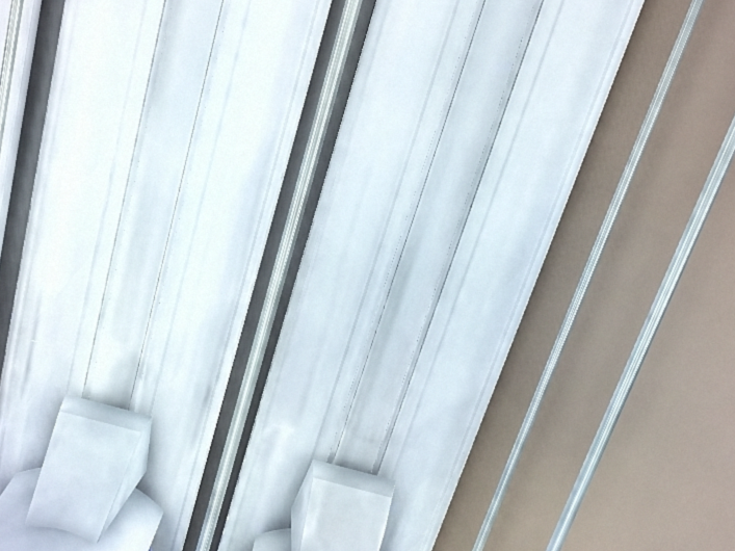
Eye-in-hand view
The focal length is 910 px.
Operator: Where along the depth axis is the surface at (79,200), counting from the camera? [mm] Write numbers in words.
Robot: two hundred fifty millimetres
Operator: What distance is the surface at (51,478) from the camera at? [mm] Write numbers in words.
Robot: two hundred fifty-six millimetres
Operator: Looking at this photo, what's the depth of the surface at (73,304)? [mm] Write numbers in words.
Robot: two hundred sixty-one millimetres
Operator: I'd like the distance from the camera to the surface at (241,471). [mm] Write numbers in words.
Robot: two hundred seventy-nine millimetres
